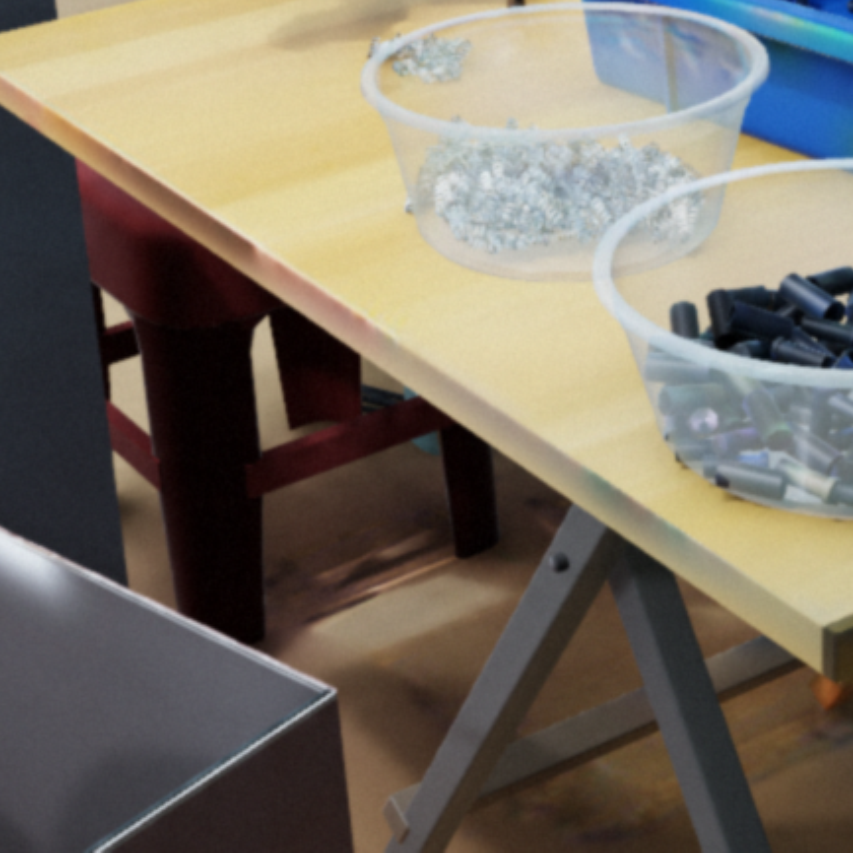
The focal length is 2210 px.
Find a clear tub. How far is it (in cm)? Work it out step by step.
Pixel: (513, 168)
Edges: (392, 141), (736, 141)
Apparent span = 736 - 392 = 344 px
Real span ≈ 11.4 cm
Depth = focal length · real span / apparent span = 2210 · 11.4 / 344 = 73.2 cm
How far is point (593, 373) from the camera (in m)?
0.680
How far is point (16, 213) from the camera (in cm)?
116.2
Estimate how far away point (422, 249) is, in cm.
77.6
